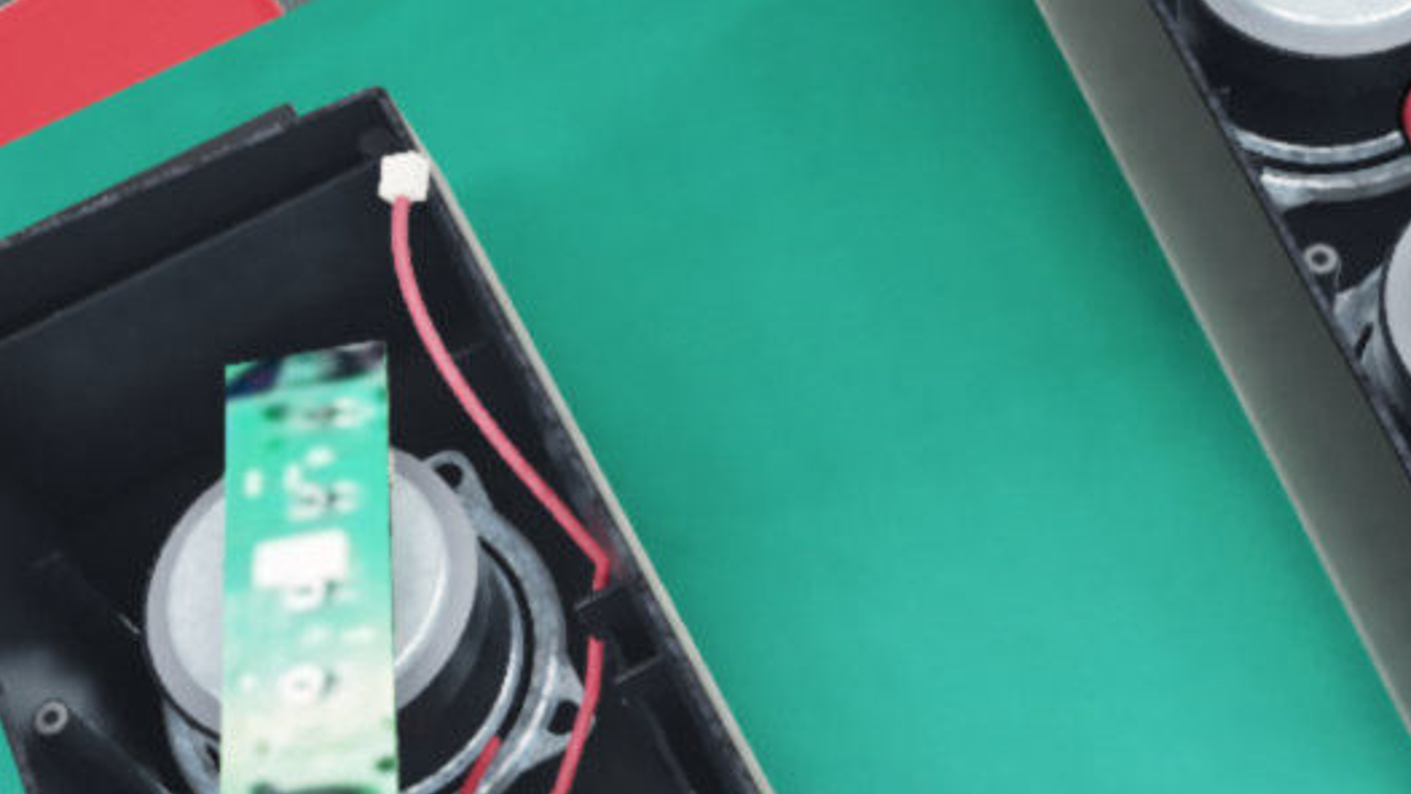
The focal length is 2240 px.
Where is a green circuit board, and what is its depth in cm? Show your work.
Pixel: (277, 709)
Edge pixels: (223, 604), (394, 604)
Span in pixels = 394 - 223 = 171 px
Physical span: about 2.7 cm
Depth = focal length * physical span / span in pixels = 2240 * 2.7 / 171 = 35.4 cm
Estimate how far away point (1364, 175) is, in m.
0.392
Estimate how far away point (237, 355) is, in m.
0.386
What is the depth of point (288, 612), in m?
0.336
